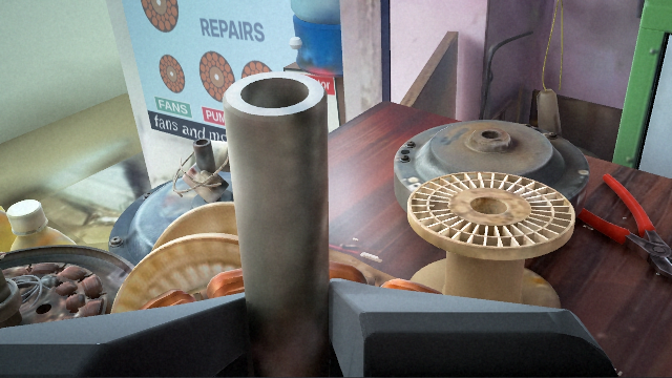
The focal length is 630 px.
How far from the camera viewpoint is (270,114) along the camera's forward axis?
0.084 m

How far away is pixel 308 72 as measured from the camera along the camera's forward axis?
171.4 centimetres

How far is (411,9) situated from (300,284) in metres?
1.331

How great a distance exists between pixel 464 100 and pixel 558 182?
81.9 centimetres

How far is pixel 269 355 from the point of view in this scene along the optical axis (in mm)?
112

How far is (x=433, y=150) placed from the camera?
612 millimetres

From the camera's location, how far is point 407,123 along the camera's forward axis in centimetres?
82.3

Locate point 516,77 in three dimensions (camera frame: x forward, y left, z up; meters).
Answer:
(1.453, -0.414, 0.257)

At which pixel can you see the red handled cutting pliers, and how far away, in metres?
[647,245], 0.566 metres

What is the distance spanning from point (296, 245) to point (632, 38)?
4.989 ft

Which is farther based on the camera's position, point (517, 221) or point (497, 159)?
point (497, 159)

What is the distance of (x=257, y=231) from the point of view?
0.096 m

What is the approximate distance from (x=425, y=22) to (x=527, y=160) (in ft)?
2.741

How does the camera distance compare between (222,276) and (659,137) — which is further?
(659,137)

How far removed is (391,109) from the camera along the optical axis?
86.0 centimetres

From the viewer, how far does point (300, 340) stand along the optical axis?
109mm

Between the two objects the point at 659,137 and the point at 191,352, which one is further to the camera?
the point at 659,137

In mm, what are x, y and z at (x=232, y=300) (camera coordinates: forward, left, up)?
(102, 17, -18)
